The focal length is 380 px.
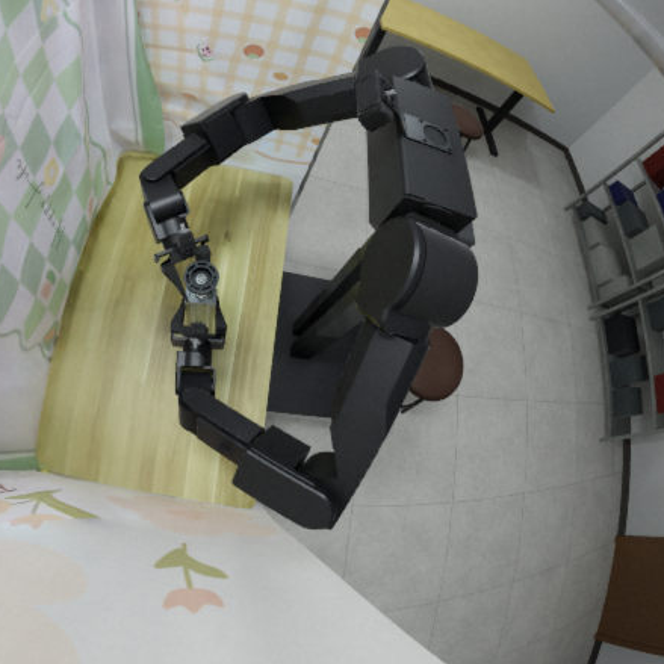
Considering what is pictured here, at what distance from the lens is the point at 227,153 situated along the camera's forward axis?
0.682 metres

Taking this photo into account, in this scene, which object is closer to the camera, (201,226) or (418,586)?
(201,226)

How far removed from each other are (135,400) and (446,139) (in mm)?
884

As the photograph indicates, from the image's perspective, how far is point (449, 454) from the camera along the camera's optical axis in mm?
1942

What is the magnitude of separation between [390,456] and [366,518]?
0.334m

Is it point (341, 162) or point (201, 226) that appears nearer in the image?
point (201, 226)

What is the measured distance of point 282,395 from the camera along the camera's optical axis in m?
1.476

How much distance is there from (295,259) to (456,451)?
1.369 m

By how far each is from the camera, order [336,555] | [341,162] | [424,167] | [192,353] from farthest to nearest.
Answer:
[341,162], [336,555], [192,353], [424,167]

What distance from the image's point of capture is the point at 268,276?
105.9cm

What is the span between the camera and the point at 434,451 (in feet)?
6.285

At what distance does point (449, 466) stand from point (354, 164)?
1.911 meters

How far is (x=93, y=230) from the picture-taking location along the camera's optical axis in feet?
2.986

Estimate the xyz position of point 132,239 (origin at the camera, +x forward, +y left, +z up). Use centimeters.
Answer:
(94.7, 56.8, 26.1)

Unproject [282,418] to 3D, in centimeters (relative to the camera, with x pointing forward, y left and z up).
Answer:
(169.9, 22.4, -39.9)

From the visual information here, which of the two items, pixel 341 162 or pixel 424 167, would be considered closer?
pixel 424 167

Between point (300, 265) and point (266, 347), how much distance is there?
1.009 m

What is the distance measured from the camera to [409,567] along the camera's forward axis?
5.576 feet

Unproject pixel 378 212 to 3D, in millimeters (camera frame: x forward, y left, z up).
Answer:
(500, -67, 163)

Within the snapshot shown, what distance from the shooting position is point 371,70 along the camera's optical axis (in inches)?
21.73

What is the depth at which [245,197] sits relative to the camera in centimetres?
110.4

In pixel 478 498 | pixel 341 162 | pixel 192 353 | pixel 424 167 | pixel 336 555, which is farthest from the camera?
pixel 341 162

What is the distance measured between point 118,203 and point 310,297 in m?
0.896
